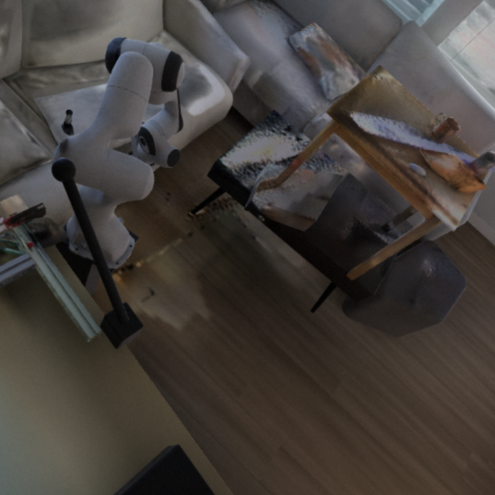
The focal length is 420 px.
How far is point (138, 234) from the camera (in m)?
2.164
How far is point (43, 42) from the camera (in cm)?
183.2
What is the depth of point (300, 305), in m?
2.307
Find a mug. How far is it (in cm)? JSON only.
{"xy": [442, 134], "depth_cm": 160.6}
